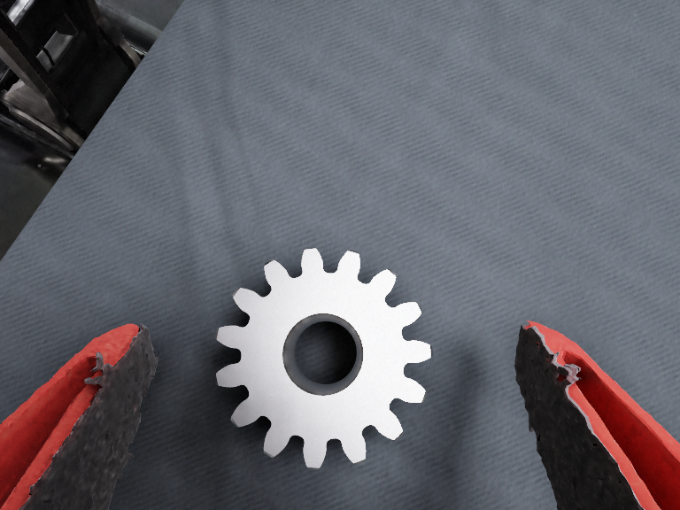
delta depth the spot at pixel 567,242 vs the metal gear at 320,421 in centimetres?
3.3 centimeters
delta depth the spot at pixel 134,220 vs the spot at pixel 130,431 in centimetres?
4.0 centimeters
delta depth the spot at pixel 65,135 vs the spot at pixel 251,43 in centimetres?
54.5 centimeters
Need depth of the spot at pixel 345,338 from the camera. Report lengths in centimetres.
12.3 centimeters
what's the real distance the spot at pixel 65,135 to the metal gear at 320,421
Report lengths in centimetres.
71.8 centimeters
For the log: distance between the spot at pixel 130,431 and the spot at pixel 567,242 in centimetres?
10.8 centimeters
